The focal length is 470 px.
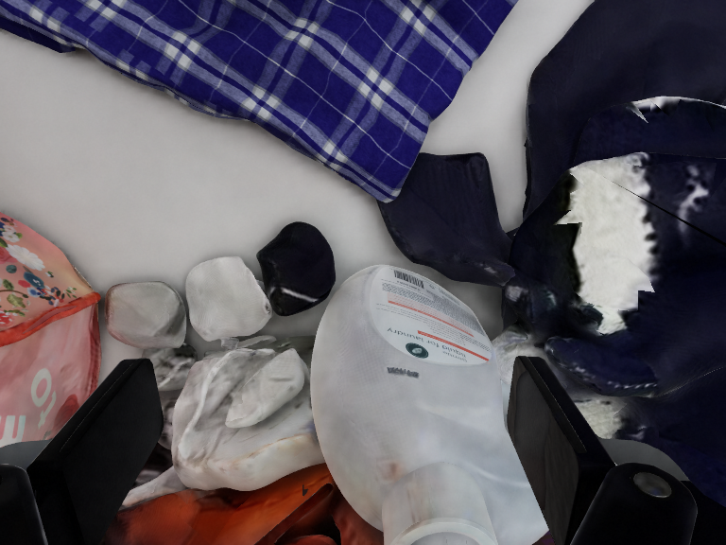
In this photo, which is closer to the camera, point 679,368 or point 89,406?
point 89,406

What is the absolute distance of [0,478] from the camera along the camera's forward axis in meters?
0.071

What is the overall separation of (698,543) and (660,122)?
1.236 ft

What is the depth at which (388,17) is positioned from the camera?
376mm

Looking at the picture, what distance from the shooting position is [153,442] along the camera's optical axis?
11.2cm

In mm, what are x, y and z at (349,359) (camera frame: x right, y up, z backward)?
(-9, -57, -313)

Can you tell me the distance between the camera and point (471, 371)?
32.8 centimetres

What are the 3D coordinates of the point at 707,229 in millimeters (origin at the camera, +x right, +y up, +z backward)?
(245, 31, -337)

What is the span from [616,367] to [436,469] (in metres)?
0.186

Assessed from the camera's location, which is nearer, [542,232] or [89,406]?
[89,406]

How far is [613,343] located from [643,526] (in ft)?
1.073

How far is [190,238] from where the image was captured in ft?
1.510

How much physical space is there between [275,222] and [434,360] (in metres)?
0.218

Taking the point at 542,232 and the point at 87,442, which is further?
the point at 542,232

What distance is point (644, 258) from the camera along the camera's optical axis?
1.140 feet

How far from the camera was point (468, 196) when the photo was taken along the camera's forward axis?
0.416 metres

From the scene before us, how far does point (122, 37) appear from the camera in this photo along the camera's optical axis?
0.366 m

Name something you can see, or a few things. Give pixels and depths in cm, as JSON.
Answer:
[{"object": "grey sock", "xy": [155, 309], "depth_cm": 45.9}, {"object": "black sock", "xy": [295, 288], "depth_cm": 42.6}, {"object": "white crumpled cloth", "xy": [229, 443], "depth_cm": 37.2}, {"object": "white sock", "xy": [217, 299], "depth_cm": 44.9}]
